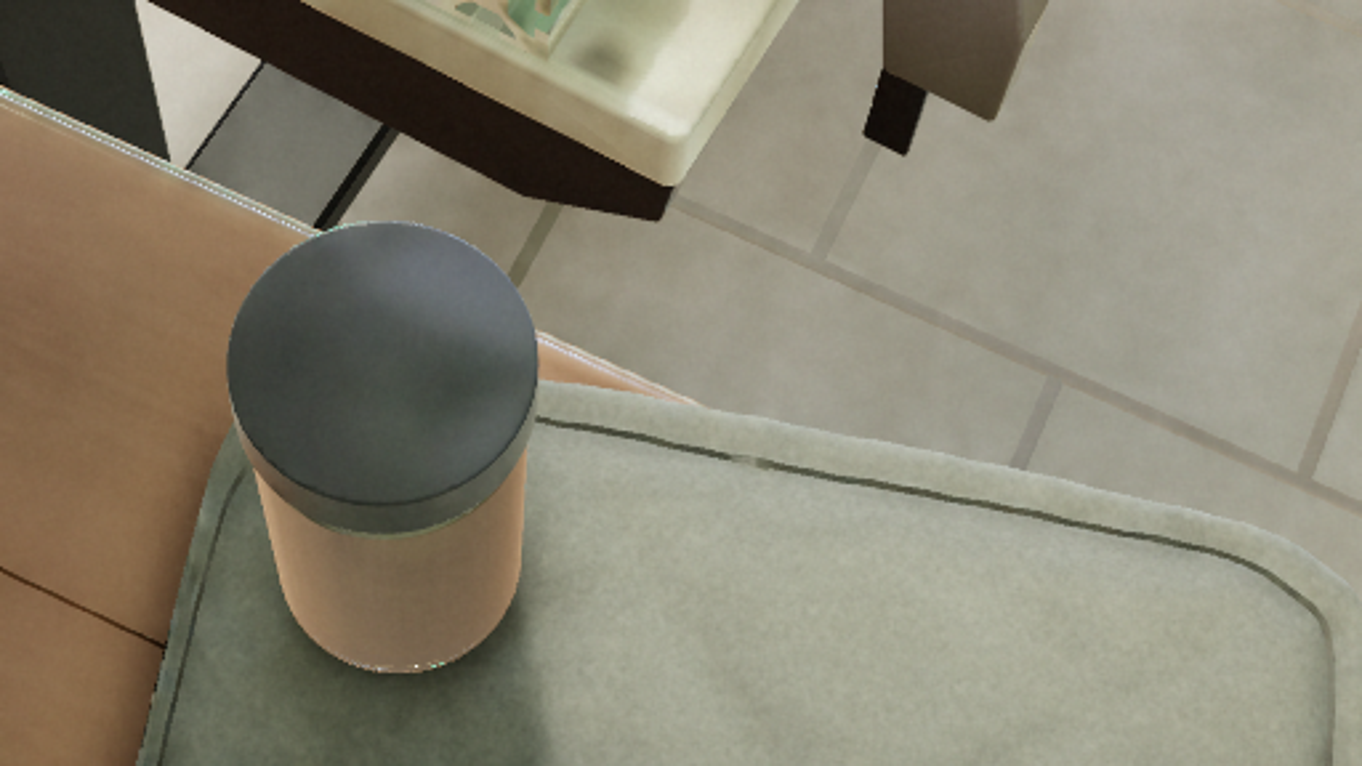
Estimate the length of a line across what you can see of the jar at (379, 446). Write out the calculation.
Real span: about 4.0 cm
Endpoints: (242, 446), (526, 446)
Span in the image = 526 - 242 = 284 px
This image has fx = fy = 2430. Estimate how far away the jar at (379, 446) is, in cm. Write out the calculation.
Distance = focal length * real span / span in the image = 2430 * 4.0 / 284 = 34.2 cm
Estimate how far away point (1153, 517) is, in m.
0.444
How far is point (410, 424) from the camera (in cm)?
34.0
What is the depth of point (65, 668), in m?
0.425
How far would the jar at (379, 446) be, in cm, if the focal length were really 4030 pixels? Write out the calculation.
Distance = focal length * real span / span in the image = 4030 * 4.0 / 284 = 56.8 cm
